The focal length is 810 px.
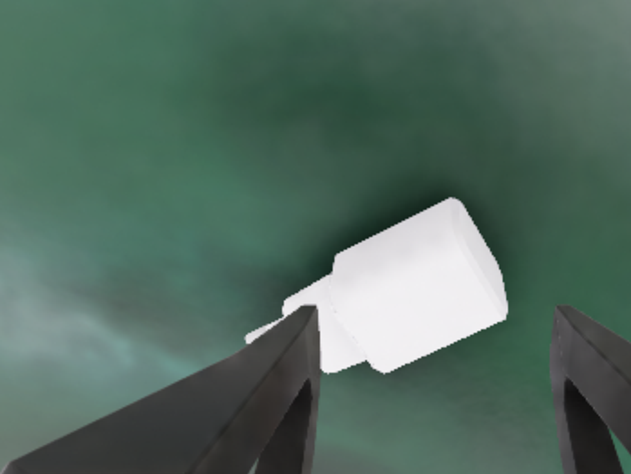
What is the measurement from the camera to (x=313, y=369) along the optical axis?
0.144 m

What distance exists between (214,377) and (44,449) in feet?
0.086

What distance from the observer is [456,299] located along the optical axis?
253 millimetres

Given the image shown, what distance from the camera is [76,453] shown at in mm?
84

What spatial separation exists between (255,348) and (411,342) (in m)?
0.150

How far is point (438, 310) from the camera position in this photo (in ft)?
0.840

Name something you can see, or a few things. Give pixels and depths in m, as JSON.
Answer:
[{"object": "white charger", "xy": [438, 259], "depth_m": 0.248}]

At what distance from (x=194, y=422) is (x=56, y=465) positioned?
1.5cm

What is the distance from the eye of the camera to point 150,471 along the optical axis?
78 millimetres

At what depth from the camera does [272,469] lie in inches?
5.25

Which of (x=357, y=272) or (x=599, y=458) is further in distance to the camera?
(x=357, y=272)

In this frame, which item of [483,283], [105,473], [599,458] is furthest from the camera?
[483,283]

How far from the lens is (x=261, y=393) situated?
10.4 centimetres

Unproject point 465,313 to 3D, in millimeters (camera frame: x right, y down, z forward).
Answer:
(49, 25, 256)

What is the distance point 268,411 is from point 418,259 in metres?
0.148

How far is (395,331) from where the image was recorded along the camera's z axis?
10.30 inches

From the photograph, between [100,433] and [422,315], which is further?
[422,315]

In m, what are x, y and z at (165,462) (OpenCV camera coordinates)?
(-0.014, 0.022, 0.080)
